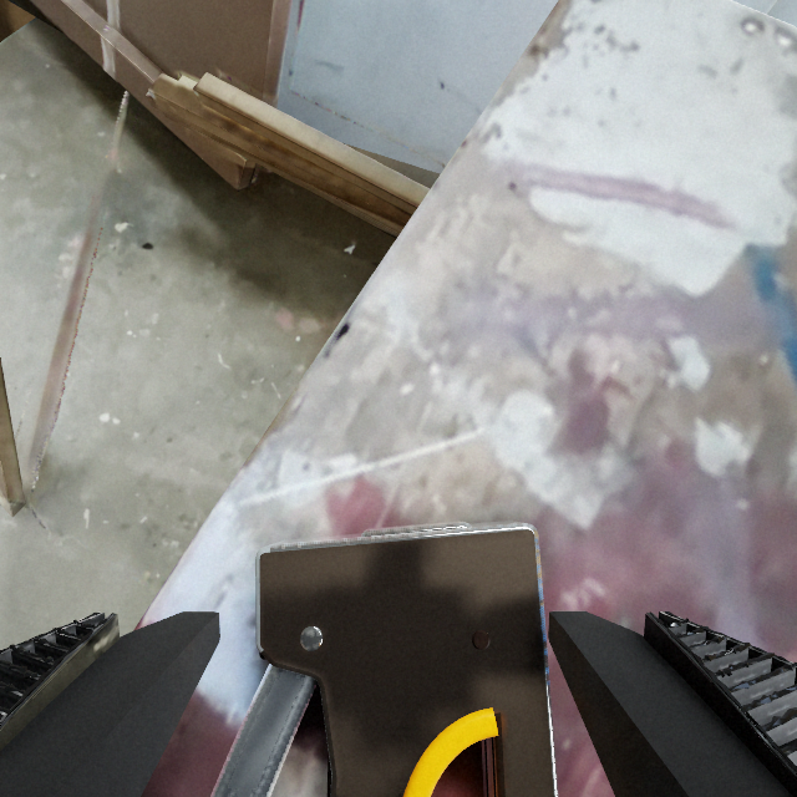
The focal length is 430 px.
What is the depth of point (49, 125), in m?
0.754
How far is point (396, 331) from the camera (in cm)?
15.7
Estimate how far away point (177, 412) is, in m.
0.643
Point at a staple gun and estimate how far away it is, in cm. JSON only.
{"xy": [417, 651], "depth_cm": 11.1}
